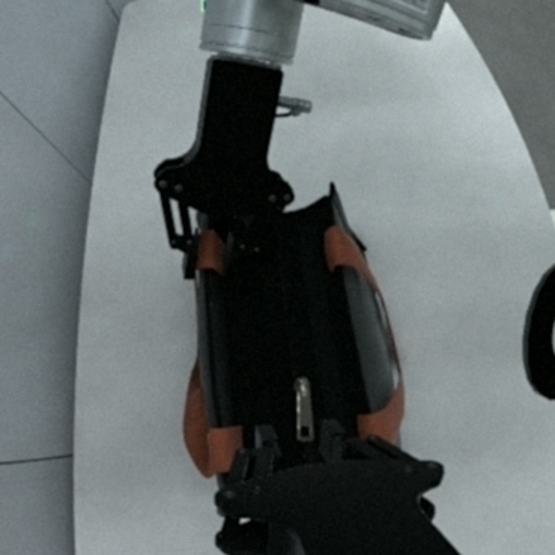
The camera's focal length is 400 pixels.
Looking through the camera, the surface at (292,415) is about 24 centimeters away.
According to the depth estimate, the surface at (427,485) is 13 centimeters from the camera.
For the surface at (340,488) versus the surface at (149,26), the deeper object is the surface at (149,26).
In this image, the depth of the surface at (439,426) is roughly 37 centimeters.
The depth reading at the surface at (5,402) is 32 centimeters.
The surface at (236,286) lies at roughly 30 centimeters from the camera.
